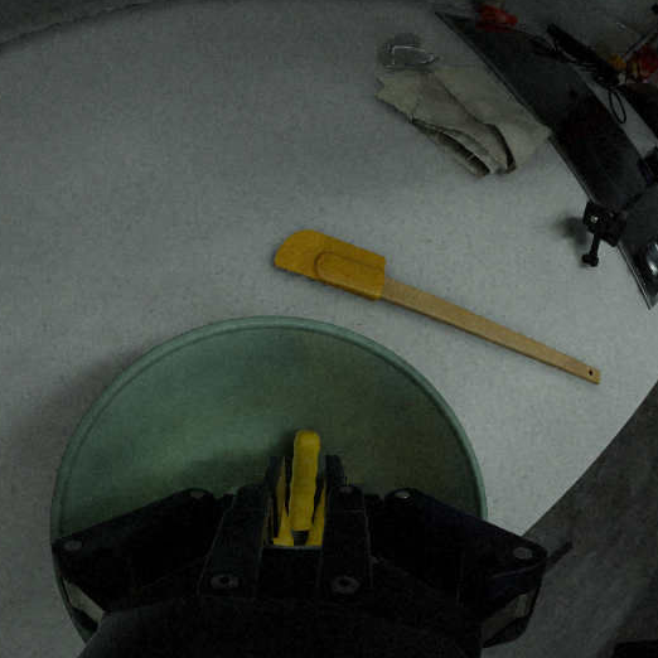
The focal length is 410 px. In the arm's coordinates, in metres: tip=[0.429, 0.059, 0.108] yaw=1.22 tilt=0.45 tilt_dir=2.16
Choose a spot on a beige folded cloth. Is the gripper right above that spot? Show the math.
Beige folded cloth: pixel (434, 106)
Going straight down, the gripper lands at: (297, 477)
Gap right in the image ≈ 0.129 m
Gap up in the image ≈ 0.325 m
Image right, in the arm's axes = (cos(yaw), sin(yaw)) = (cos(1.22), sin(1.22)) = (0.344, 0.939)
Image up, in the arm's axes = (-sin(yaw), cos(yaw)) = (-0.939, 0.344)
Move = gap right · image right + gap up · image up = 0.129 · (0.344, 0.939) + 0.325 · (-0.939, 0.344) = (-0.261, 0.233) m
Goal = tip + move = (0.429, 0.059) + (-0.261, 0.233) = (0.168, 0.292) m
Length of the move = √((-0.261)² + 0.233²) = 0.350 m
Lined up (within 0.02 m)? 0.350 ≥ 0.02, so no
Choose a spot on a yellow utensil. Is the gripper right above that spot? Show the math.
Yellow utensil: pixel (338, 264)
Going straight down, the gripper lands at: (297, 477)
Gap right in the image ≈ 0.027 m
Gap up in the image ≈ 0.129 m
Image right, in the arm's axes = (cos(yaw), sin(yaw)) = (cos(1.22), sin(1.22)) = (0.344, 0.939)
Image up, in the arm's axes = (-sin(yaw), cos(yaw)) = (-0.939, 0.344)
Move = gap right · image right + gap up · image up = 0.027 · (0.344, 0.939) + 0.129 · (-0.939, 0.344) = (-0.112, 0.070) m
Goal = tip + move = (0.429, 0.059) + (-0.112, 0.070) = (0.317, 0.129) m
Length of the move = √((-0.112)² + 0.070²) = 0.132 m
Lined up (within 0.02 m)? 0.132 ≥ 0.02, so no
